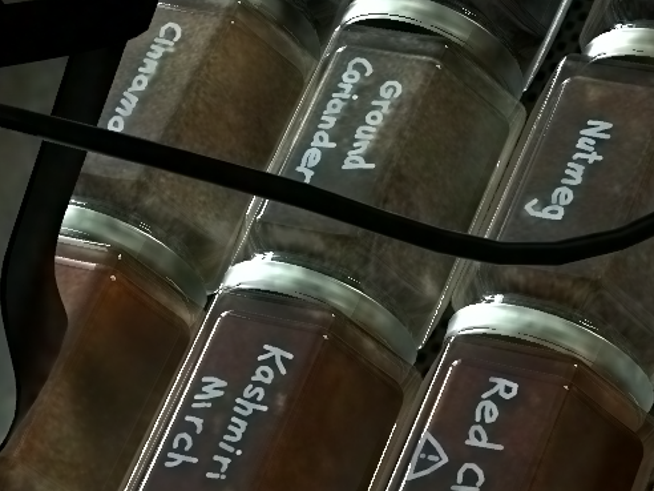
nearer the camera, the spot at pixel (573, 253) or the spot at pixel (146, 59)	the spot at pixel (573, 253)
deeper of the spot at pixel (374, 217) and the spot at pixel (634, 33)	the spot at pixel (634, 33)
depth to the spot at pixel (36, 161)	17.4 in
